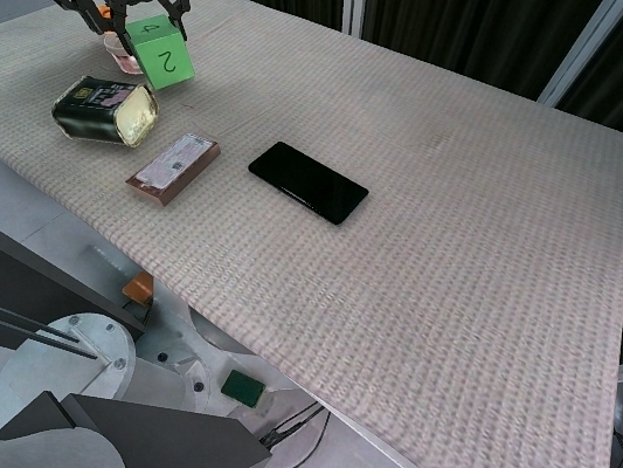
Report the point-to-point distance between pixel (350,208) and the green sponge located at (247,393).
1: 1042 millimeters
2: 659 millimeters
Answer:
2
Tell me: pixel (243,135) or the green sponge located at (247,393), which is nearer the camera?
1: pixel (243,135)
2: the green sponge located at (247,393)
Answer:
1
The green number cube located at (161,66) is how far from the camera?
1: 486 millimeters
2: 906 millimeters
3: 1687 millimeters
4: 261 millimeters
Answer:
1
